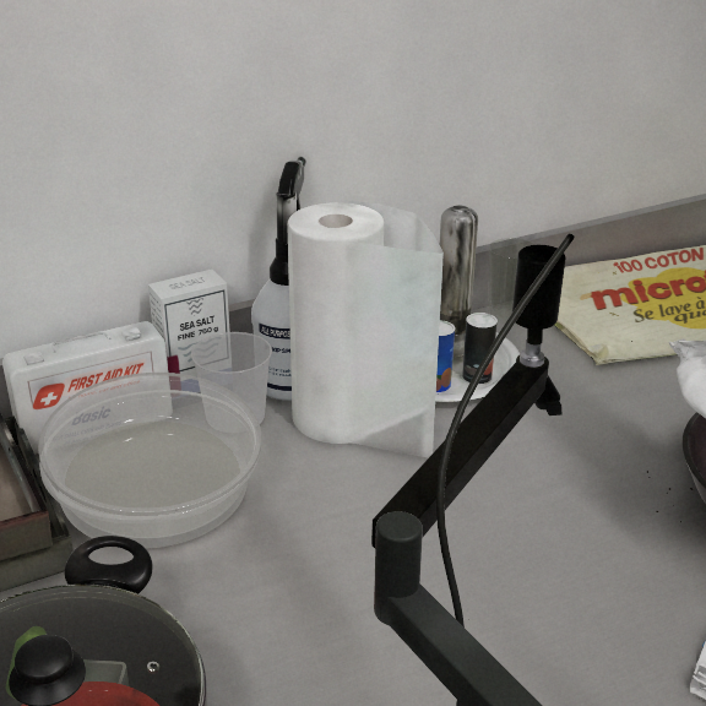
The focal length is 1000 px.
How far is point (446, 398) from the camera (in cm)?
131.4
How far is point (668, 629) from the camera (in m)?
0.98
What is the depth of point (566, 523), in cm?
111.9
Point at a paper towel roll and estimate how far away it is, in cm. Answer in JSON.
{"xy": [387, 272], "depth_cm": 113.1}
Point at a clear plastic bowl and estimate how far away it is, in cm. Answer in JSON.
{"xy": [150, 439], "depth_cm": 125.2}
